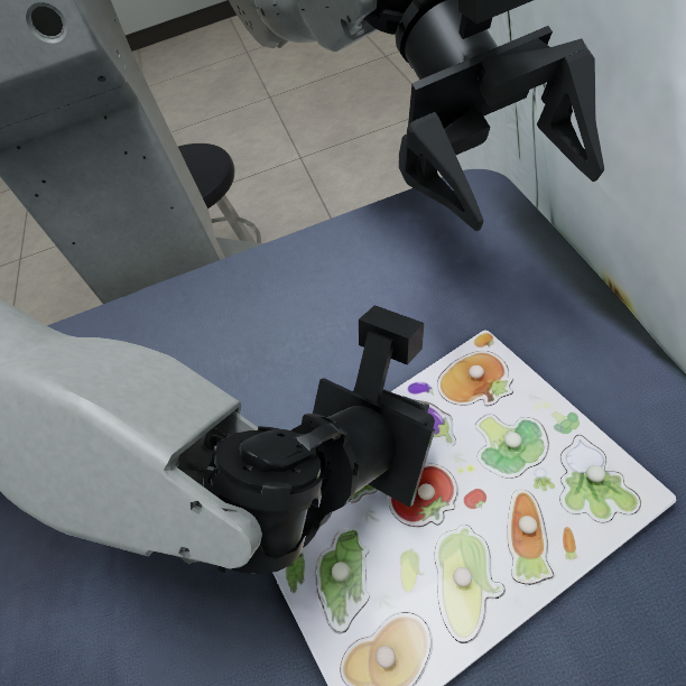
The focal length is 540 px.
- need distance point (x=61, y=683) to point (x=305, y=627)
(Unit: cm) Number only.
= 20.6
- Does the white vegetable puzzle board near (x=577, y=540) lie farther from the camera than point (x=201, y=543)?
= Yes.
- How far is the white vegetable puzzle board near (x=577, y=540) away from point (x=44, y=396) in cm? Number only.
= 38.3
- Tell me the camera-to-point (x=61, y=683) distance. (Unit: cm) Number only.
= 43.0
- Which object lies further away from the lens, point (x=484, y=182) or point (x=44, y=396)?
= point (x=484, y=182)
